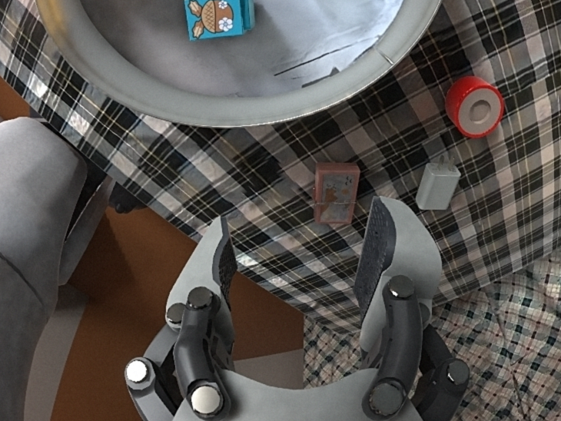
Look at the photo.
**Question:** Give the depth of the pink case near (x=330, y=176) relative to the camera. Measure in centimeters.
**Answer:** 27.5 cm

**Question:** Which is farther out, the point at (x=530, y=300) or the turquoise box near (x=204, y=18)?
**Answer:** the point at (x=530, y=300)

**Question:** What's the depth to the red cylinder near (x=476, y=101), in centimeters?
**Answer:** 19.5 cm

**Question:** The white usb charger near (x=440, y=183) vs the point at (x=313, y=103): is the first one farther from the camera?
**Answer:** yes

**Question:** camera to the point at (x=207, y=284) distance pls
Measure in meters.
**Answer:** 0.097 m

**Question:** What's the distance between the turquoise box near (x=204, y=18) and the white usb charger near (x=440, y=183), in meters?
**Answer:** 0.256 m

